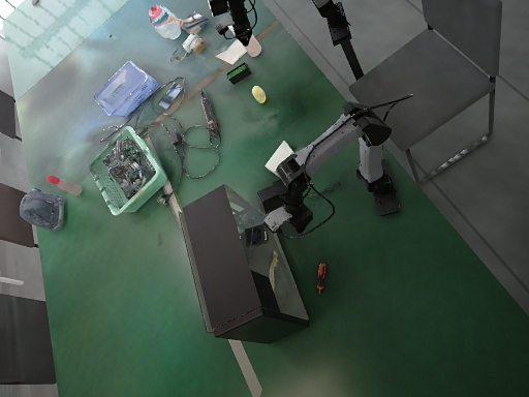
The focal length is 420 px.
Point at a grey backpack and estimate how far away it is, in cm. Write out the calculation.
Pixel: (34, 209)
Endpoints: (37, 226), (47, 193)
Size in pixels = sqrt((47 - 37)**2 + (226 - 193)**2) = 34 px
True size ~ 16.7 cm
Distance = focal length * true size / size in pixels = 420 * 16.7 / 34 = 206.3 cm
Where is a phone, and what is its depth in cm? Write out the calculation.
Pixel: (169, 95)
Endpoints: (162, 107), (179, 84)
Size in pixels = sqrt((179 - 162)**2 + (107 - 84)**2) = 29 px
True size ~ 14.1 cm
Distance = focal length * true size / size in pixels = 420 * 14.1 / 29 = 204.2 cm
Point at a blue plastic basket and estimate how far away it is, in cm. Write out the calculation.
Pixel: (137, 89)
Endpoints: (105, 112), (145, 72)
Size in pixels = sqrt((145 - 105)**2 + (112 - 72)**2) = 57 px
True size ~ 28.9 cm
Distance = focal length * true size / size in pixels = 420 * 28.9 / 57 = 212.9 cm
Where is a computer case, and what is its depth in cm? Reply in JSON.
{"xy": [260, 311], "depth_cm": 109.0}
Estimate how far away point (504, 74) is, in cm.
215.8
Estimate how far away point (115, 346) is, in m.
1.699
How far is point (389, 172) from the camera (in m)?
1.430
